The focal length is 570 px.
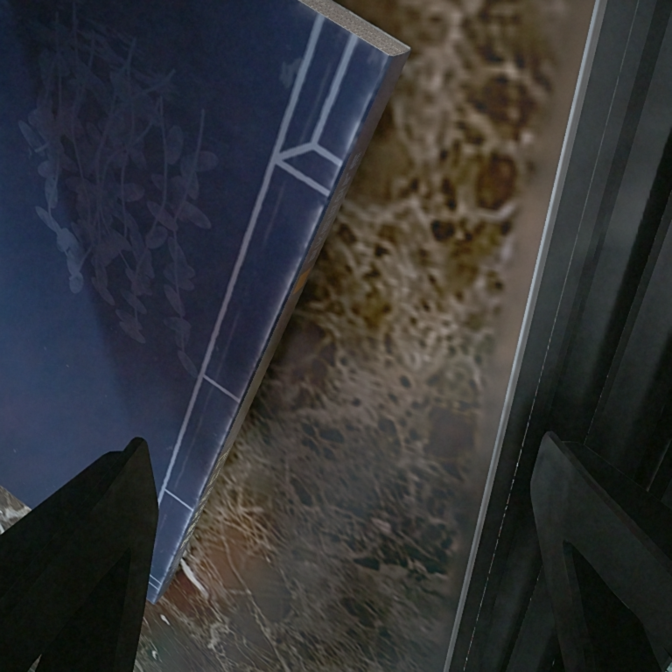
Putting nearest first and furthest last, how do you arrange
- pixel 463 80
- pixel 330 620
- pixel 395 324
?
pixel 463 80 < pixel 395 324 < pixel 330 620

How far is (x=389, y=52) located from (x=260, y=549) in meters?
0.128

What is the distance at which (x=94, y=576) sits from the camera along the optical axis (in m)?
0.074

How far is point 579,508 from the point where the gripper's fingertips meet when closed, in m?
0.036

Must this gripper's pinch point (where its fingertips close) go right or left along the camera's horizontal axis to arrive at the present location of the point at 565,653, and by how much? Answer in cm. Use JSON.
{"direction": "right", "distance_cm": 3.2}

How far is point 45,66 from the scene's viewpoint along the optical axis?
0.092 meters

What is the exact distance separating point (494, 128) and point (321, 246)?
0.032m

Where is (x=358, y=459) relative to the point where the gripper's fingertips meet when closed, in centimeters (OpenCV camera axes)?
(0.2, 0.2, 1.9)

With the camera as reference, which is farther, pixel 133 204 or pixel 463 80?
pixel 133 204

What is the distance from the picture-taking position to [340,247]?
0.094 metres

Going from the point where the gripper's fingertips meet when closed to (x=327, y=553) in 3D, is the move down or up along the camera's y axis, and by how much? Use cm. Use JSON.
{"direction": "down", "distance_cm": 2.9}

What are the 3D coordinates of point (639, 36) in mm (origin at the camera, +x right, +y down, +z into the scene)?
(42, -42, 80)

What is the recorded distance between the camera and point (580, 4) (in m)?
0.063

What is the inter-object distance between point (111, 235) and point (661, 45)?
0.315ft

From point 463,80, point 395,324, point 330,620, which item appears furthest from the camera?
point 330,620

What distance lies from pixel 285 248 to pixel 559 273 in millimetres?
46

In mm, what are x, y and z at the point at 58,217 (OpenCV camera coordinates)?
(-53, -23, 110)

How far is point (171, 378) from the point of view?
0.120 m

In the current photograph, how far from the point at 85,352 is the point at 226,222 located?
0.192 ft

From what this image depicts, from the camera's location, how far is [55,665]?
0.080m

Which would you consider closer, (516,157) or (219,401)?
(516,157)

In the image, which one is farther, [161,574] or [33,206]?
[161,574]

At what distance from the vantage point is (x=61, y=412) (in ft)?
0.490

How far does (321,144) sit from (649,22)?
0.158 ft

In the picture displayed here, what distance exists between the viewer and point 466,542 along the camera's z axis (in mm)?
116

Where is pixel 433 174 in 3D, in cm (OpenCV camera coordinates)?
(1.4, -2.3, 8.1)

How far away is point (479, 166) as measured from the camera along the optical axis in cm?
7.7
